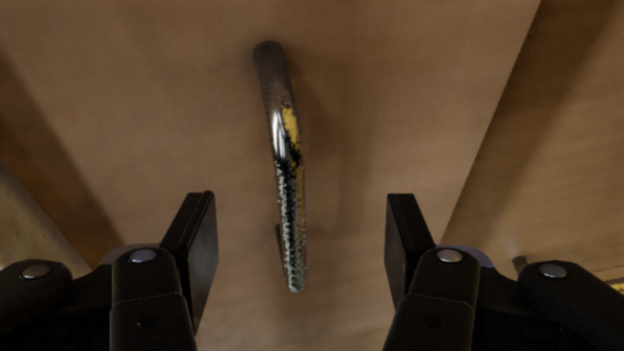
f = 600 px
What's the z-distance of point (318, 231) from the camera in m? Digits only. 0.254
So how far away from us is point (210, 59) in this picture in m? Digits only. 0.155
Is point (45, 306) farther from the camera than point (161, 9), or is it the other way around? point (161, 9)
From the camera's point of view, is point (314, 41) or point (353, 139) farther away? point (353, 139)
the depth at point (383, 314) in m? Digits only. 0.373
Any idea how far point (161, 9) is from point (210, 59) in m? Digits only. 0.021
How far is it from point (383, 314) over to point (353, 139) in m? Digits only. 0.201
